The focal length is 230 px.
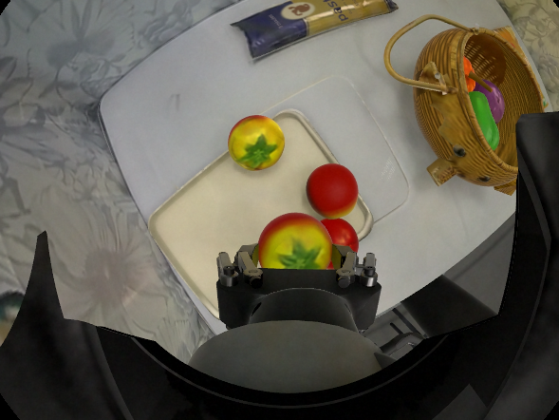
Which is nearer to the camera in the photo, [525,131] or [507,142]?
[525,131]

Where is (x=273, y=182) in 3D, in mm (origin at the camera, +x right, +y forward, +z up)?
(-8, 334, 39)

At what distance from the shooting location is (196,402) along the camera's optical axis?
1.2cm

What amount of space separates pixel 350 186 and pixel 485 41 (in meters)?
0.347

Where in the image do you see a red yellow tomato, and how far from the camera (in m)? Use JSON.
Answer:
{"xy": [331, 192], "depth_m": 0.262}

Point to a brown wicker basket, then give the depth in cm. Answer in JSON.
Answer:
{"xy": [453, 128], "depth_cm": 20.9}

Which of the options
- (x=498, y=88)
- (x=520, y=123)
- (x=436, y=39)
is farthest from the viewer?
(x=498, y=88)

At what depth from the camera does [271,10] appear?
0.276 m

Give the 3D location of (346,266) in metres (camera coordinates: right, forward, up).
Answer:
(0.040, 0.131, -0.033)

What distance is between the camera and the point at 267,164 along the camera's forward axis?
291mm

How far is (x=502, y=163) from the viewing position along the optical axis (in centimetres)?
18.7

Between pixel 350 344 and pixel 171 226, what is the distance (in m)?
0.361

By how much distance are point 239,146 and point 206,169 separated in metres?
0.085

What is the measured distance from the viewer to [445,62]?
0.187m

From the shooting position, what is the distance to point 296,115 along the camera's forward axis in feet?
1.029

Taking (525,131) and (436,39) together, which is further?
(436,39)

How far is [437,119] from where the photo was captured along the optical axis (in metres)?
0.223

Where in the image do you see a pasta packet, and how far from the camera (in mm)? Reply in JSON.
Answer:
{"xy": [304, 13], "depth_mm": 274}

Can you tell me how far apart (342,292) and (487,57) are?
45.5 cm

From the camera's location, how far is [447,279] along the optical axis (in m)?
0.418
